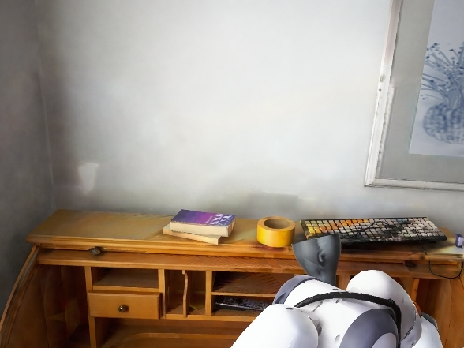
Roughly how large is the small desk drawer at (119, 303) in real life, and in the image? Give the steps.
True size ~ 20.7 cm
Opposite edges: (88, 303), (160, 305)
Size in pixels = sqrt((160 - 88)**2 + (305 - 303)**2) = 72 px
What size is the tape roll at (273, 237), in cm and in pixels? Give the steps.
True size ~ 10.8 cm
Opposite edges: (257, 231), (294, 231)
Size in pixels = 294 - 257 = 37 px
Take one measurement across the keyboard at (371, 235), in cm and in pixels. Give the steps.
True size ~ 43.1 cm
Opposite edges: (305, 235), (444, 235)
Size in pixels = 444 - 305 = 139 px
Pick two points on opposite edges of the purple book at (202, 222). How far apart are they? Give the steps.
True size ~ 18.1 cm
Opposite edges: (170, 219), (234, 226)
Size in pixels = sqrt((234 - 170)**2 + (226 - 219)**2) = 64 px
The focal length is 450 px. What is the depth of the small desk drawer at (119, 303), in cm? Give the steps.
Depth = focal length * true size / size in pixels = 450 * 20.7 / 72 = 129.4 cm
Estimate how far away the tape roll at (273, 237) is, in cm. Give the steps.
Depth = focal length * true size / size in pixels = 450 * 10.8 / 37 = 131.4 cm
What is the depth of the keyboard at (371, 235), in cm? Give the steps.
Depth = focal length * true size / size in pixels = 450 * 43.1 / 139 = 139.5 cm
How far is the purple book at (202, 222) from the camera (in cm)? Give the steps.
Depth = focal length * true size / size in pixels = 450 * 18.1 / 64 = 127.3 cm
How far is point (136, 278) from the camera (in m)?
1.37
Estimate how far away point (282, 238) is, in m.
1.26
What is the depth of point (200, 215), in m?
1.33
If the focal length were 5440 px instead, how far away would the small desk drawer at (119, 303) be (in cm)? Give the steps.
Depth = focal length * true size / size in pixels = 5440 * 20.7 / 72 = 1564.0 cm
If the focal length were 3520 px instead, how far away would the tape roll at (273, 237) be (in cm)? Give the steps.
Depth = focal length * true size / size in pixels = 3520 * 10.8 / 37 = 1027.5 cm
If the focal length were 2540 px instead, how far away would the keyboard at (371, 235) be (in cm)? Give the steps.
Depth = focal length * true size / size in pixels = 2540 * 43.1 / 139 = 787.6 cm
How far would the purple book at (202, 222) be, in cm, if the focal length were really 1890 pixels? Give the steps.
Depth = focal length * true size / size in pixels = 1890 * 18.1 / 64 = 534.5 cm
